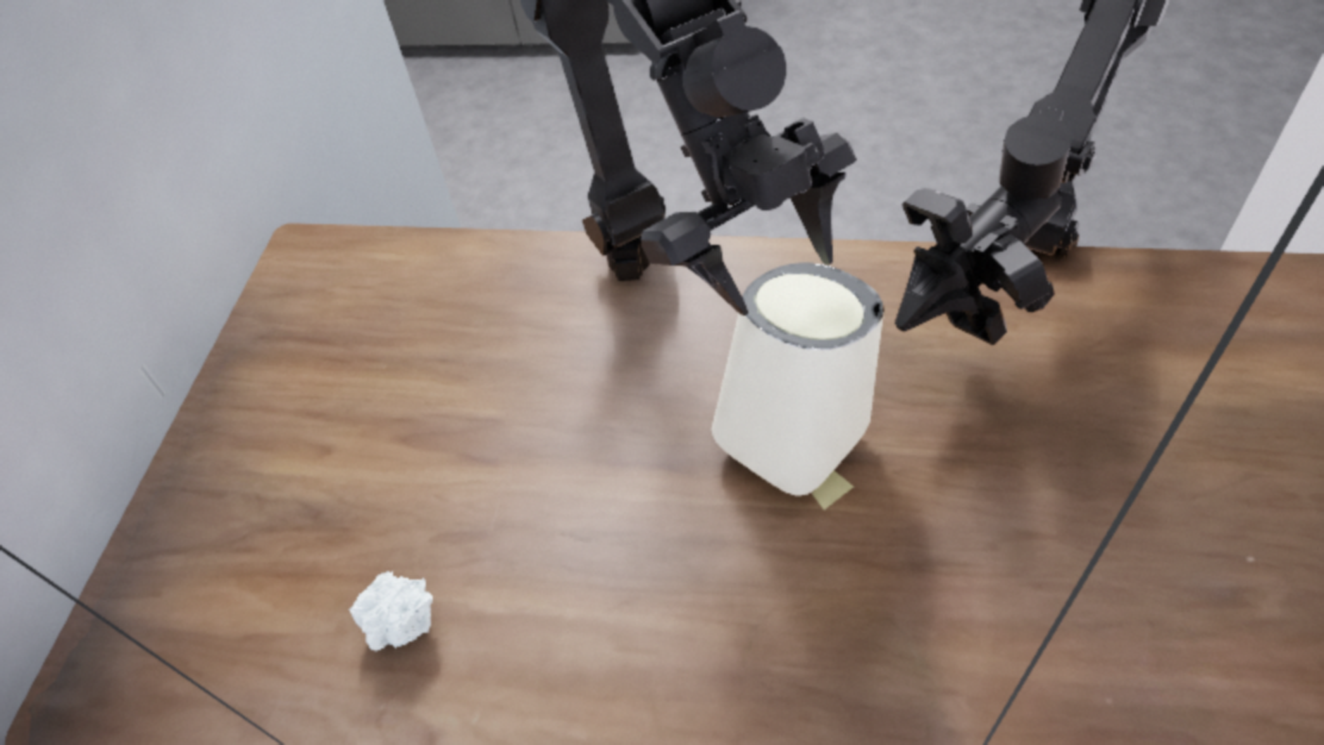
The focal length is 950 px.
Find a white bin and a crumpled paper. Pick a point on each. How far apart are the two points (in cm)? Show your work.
White bin: at (812, 406), depth ~ 85.5 cm
Crumpled paper: at (397, 621), depth ~ 86.2 cm
Difference across the image ~ 42.5 cm
Depth difference = 86.2 - 85.5 = 0.7 cm
Distance = sqrt(difference across the image**2 + depth difference**2) = sqrt(42.5**2 + 0.7**2) = 42.5 cm
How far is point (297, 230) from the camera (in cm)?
129.1
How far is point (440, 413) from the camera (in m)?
1.079
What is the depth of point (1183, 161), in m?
2.241
